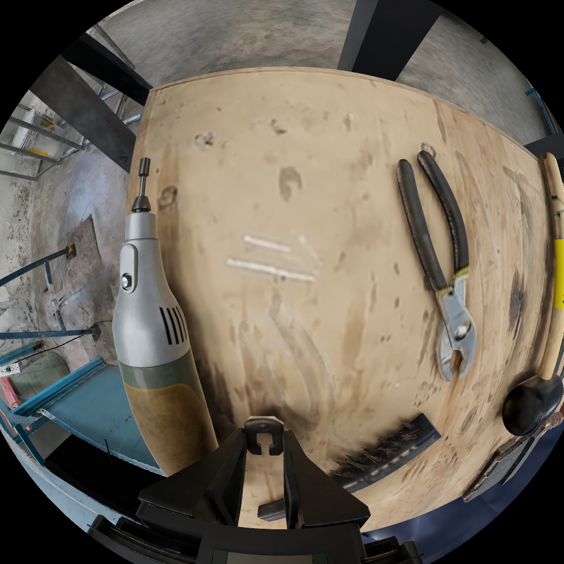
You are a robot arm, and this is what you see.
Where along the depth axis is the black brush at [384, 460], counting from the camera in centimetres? Its depth is about 11.2 centimetres.
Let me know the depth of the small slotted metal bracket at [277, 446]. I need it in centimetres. Somewhere near 11.0 centimetres.
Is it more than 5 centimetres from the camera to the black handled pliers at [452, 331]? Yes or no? yes
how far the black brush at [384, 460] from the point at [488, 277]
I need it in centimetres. I'd say 15.7 centimetres.
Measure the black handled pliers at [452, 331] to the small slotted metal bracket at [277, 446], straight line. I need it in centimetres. Roughly 13.2 centimetres.
